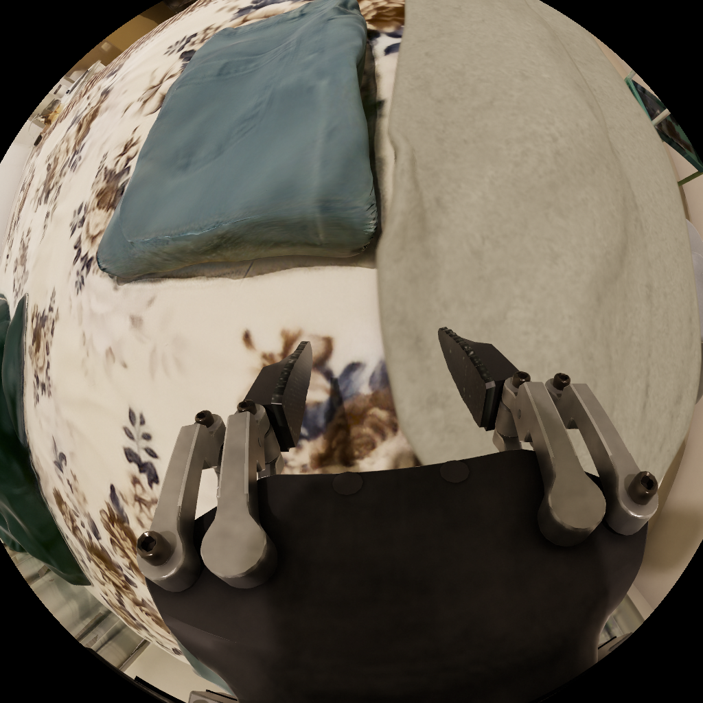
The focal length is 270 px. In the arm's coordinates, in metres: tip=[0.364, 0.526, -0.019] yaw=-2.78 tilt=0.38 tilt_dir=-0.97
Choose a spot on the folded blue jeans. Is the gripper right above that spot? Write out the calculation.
Folded blue jeans: pixel (270, 154)
Going straight down, the gripper lands at: (377, 339)
Offset right in the image ≈ -0.042 m
Offset up in the image ≈ 0.109 m
Image right, in the arm's axes = (cos(yaw), sin(yaw)) = (cos(-2.78), sin(-2.78)) = (-0.935, -0.354)
Image up, in the arm's axes = (-sin(yaw), cos(yaw)) = (0.354, -0.935)
Move = offset right × image right + offset up × image up = -0.042 × (-0.935, -0.354) + 0.109 × (0.354, -0.935) = (0.078, -0.087) m
Goal = tip + move = (0.364, 0.526) + (0.078, -0.087) = (0.442, 0.439) m
Length of the move = √(0.078² + (-0.087)²) = 0.117 m
Lined up (within 0.02 m)? 0.117 ≥ 0.02, so no
